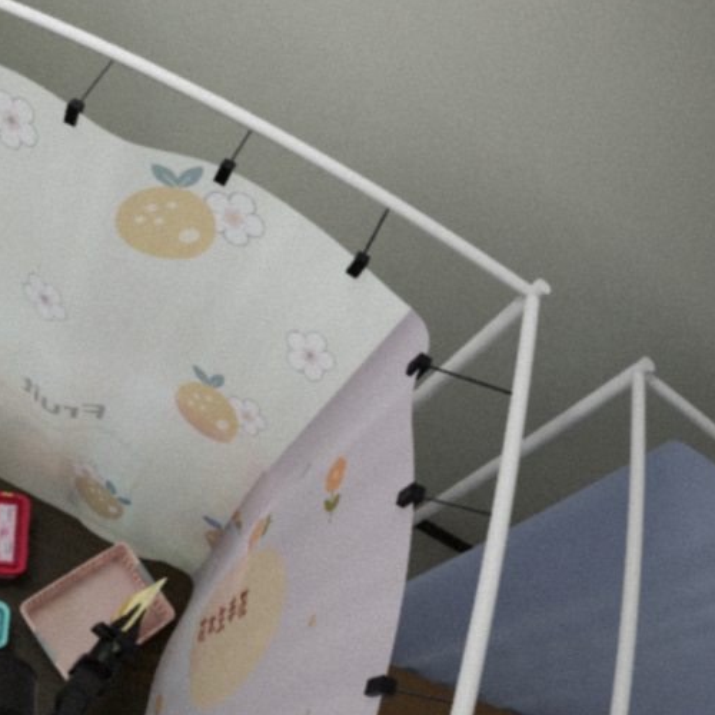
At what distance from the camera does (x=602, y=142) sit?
4.945 ft

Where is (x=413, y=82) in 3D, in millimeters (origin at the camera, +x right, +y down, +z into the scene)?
(132, -647, 1553)

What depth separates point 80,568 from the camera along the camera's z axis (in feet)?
4.547

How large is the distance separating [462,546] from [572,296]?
1428mm

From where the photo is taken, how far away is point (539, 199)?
1.670 m

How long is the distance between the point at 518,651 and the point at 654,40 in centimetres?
137.9

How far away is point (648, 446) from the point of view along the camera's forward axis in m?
2.133

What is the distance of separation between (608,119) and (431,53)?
42.1 cm

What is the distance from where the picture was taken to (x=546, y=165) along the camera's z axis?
159.8cm

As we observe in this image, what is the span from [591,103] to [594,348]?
2.445 feet

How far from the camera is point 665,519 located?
3.214ft

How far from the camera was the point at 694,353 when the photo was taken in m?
1.824

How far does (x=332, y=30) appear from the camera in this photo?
151.3cm

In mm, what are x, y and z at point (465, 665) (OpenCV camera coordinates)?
(88, 244, 515)

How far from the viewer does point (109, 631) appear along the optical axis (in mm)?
1211

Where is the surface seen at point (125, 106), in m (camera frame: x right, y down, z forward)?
(-0.637, -0.720, 1.811)
